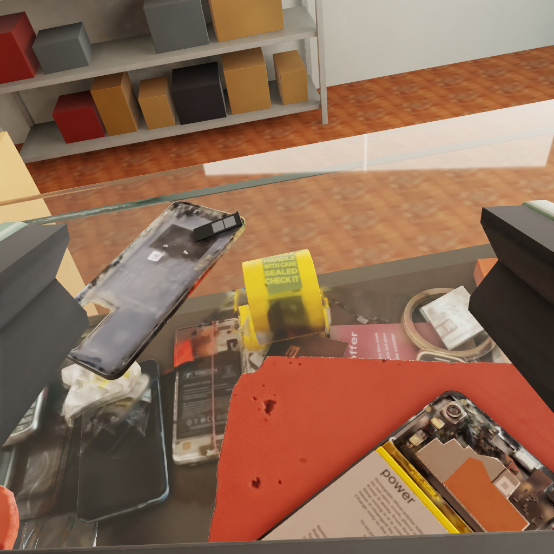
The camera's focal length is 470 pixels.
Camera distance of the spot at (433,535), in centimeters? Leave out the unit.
2.5
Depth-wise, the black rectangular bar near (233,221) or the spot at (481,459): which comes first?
spot at (481,459)
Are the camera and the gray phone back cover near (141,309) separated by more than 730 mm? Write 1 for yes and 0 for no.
0
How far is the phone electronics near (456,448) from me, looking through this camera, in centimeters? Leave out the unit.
22.9
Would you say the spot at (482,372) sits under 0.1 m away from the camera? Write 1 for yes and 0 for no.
0
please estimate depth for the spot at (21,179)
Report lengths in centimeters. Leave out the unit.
103.7
